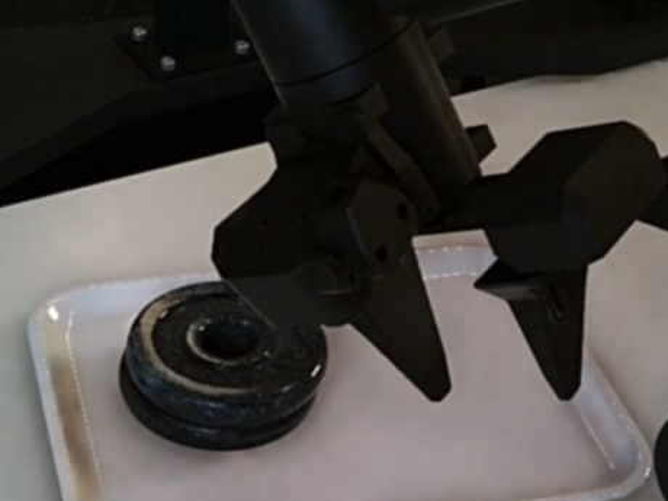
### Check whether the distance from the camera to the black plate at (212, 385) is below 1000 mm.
yes

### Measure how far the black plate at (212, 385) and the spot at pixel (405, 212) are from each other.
201 mm

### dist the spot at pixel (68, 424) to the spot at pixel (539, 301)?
251 mm

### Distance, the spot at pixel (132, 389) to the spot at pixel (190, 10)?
313 mm

